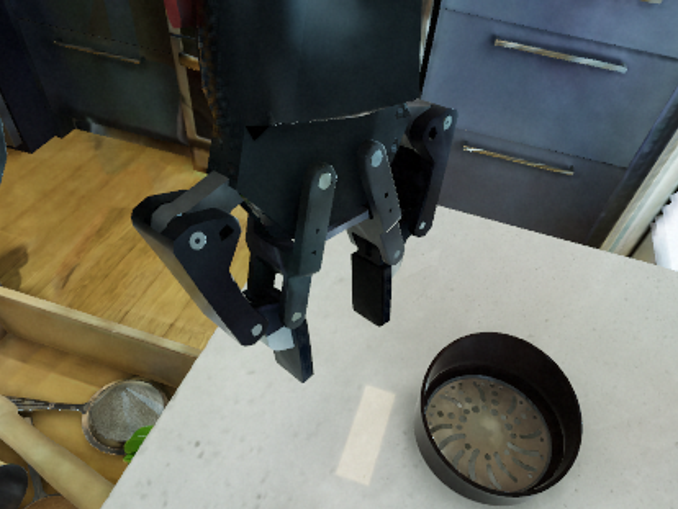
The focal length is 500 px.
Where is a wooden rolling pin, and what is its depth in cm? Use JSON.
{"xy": [35, 445], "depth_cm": 51.8}
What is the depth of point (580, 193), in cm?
155.3
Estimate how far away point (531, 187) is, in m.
1.58
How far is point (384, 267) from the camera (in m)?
0.23
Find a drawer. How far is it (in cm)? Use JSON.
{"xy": [555, 79], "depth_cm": 133.3}
